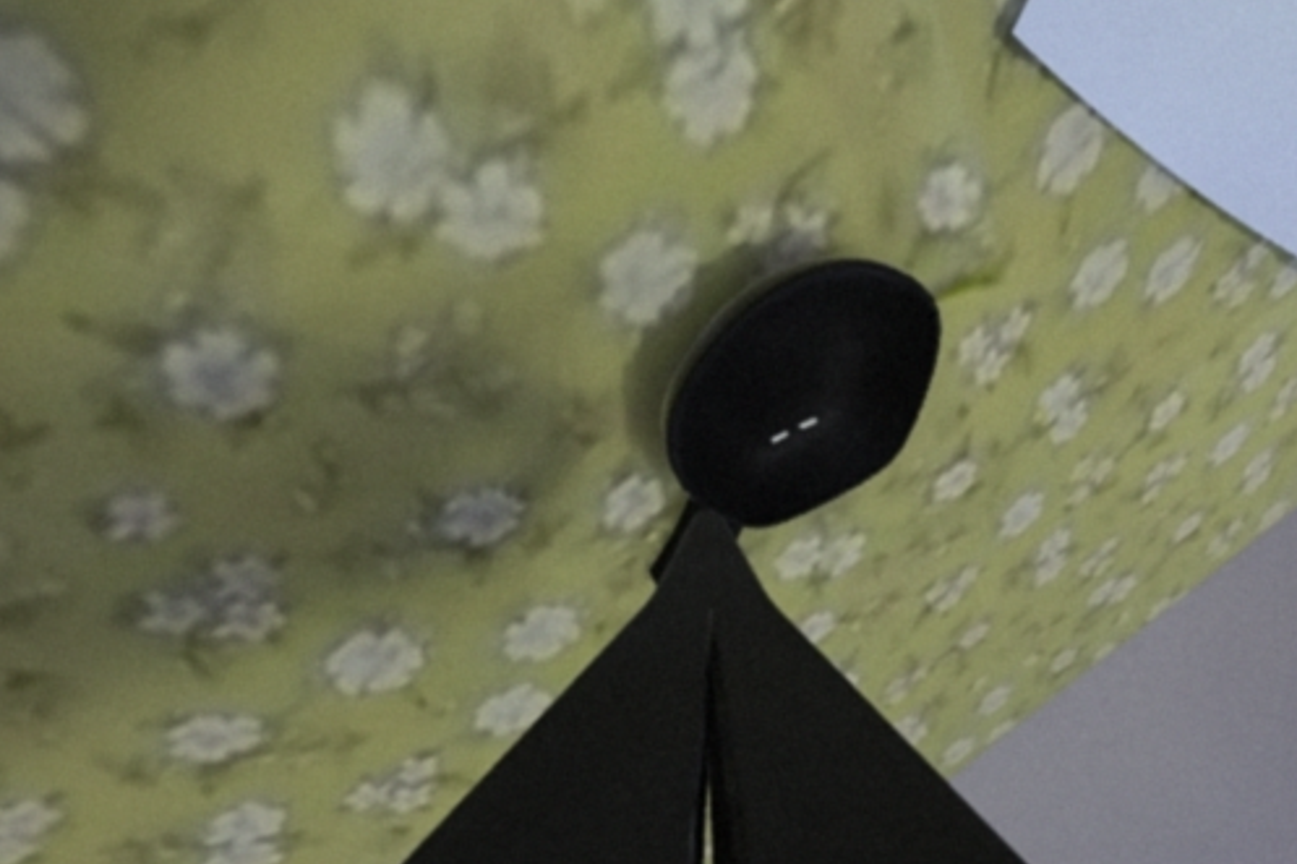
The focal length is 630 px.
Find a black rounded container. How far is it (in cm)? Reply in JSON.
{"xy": [799, 340], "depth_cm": 15.8}
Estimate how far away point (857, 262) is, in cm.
12.8
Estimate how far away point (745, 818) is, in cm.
4.5
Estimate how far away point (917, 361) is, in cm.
15.8
